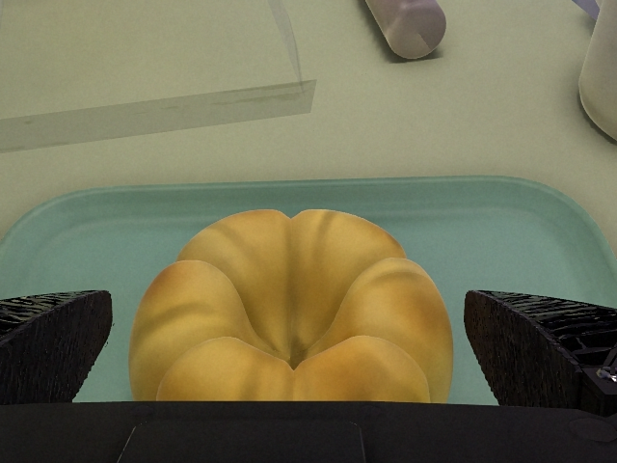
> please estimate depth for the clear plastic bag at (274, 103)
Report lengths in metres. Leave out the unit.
0.311
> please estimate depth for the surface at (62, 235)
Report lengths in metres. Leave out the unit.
0.265
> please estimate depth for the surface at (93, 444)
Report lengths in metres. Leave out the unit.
0.066
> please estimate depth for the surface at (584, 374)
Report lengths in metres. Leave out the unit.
0.115
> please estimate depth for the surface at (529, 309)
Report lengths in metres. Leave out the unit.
0.150
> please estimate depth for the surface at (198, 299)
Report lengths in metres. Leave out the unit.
0.178
